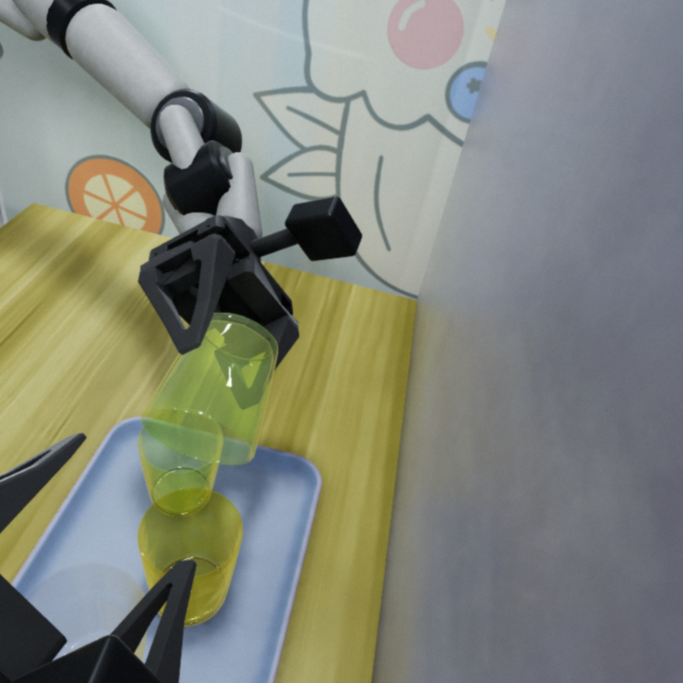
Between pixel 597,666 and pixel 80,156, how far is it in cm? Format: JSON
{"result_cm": 89.3}
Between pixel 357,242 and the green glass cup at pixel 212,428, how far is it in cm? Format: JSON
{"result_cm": 16.7}
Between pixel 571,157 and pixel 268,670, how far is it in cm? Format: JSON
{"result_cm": 40.7}
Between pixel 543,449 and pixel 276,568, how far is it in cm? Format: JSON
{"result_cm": 37.3}
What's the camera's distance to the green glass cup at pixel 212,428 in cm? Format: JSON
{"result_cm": 39.4}
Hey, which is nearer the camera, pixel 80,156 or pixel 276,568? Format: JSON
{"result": "pixel 276,568"}
